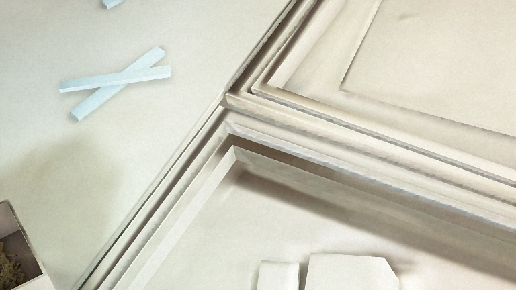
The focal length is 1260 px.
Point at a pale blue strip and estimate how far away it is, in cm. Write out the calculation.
Position in the image: (113, 78)
Edges: (59, 87), (170, 70)
Apparent size = sqrt((170 - 59)^2 + (87 - 70)^2) = 112 px
True size: about 12.1 cm
Distance = focal length * true size / apparent size = 1260 * 12.1 / 112 = 136.1 cm
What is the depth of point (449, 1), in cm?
138.3
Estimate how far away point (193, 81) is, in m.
1.33
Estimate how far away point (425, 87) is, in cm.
130.5
